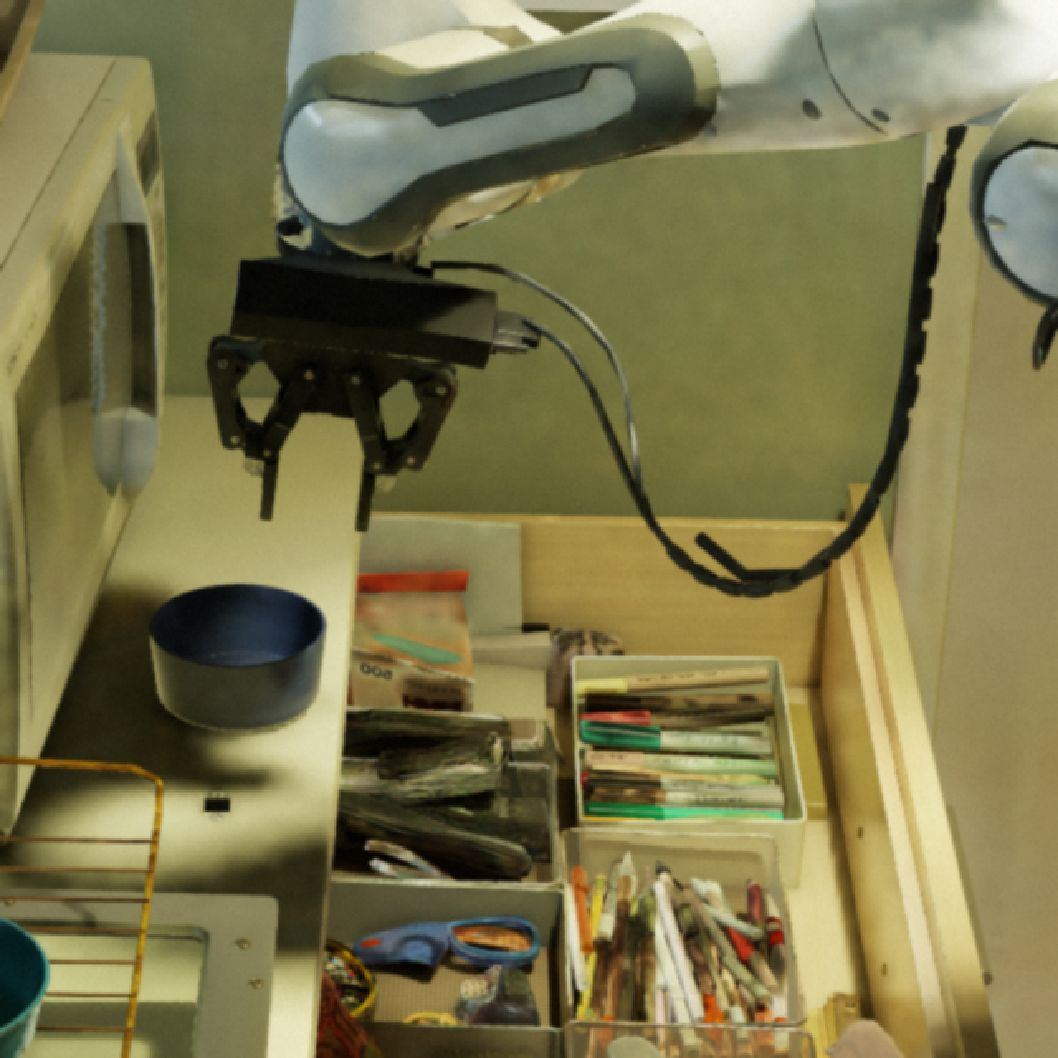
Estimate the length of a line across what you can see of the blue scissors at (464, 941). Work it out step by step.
Real size: about 11.8 cm
Opposite edges: (357, 941), (540, 941)
Size in the image = 540 - 357 = 183 px
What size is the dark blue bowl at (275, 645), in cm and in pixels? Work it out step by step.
Real size: about 10.3 cm
Opposite edges: (152, 657), (323, 657)
Size in the image = 323 - 152 = 171 px
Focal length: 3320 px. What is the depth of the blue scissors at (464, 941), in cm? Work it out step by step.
Distance = focal length * real size / size in the image = 3320 * 11.8 / 183 = 214.1 cm
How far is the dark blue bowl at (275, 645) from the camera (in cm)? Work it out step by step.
Distance = focal length * real size / size in the image = 3320 * 10.3 / 171 = 200.0 cm
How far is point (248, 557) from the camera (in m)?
2.210
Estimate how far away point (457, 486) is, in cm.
247.4
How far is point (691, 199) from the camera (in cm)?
237.0
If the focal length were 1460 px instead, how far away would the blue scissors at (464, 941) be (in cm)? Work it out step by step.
Distance = focal length * real size / size in the image = 1460 * 11.8 / 183 = 94.1 cm
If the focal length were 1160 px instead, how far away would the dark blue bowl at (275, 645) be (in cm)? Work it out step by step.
Distance = focal length * real size / size in the image = 1160 * 10.3 / 171 = 69.9 cm
